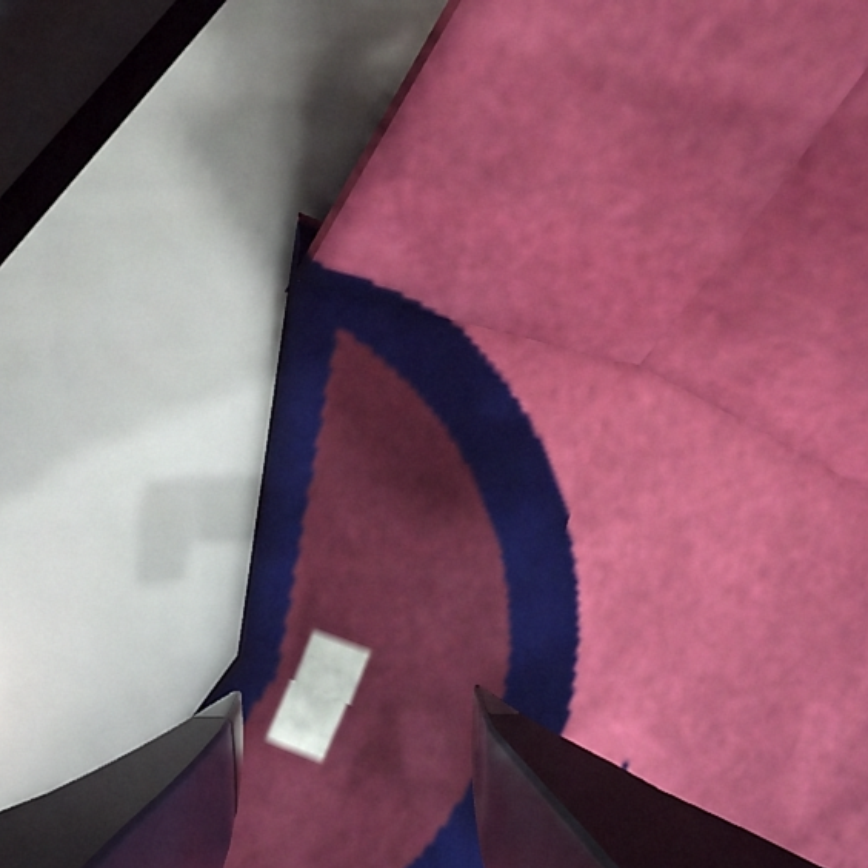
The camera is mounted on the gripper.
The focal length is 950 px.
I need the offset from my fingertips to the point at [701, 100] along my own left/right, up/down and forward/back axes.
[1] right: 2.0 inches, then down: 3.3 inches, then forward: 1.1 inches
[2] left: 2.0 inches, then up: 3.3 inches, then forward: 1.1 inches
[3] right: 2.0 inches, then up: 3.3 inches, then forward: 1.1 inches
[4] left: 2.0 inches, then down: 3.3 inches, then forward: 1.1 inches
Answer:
3
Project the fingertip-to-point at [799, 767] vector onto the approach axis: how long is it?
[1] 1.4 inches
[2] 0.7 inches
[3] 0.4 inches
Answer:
1
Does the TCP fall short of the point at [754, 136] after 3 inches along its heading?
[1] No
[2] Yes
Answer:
1
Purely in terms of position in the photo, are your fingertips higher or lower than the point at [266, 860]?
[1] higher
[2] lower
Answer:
1
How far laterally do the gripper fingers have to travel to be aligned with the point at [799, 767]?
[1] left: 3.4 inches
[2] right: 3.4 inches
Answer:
2
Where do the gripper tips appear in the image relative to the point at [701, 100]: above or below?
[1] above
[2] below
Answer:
2
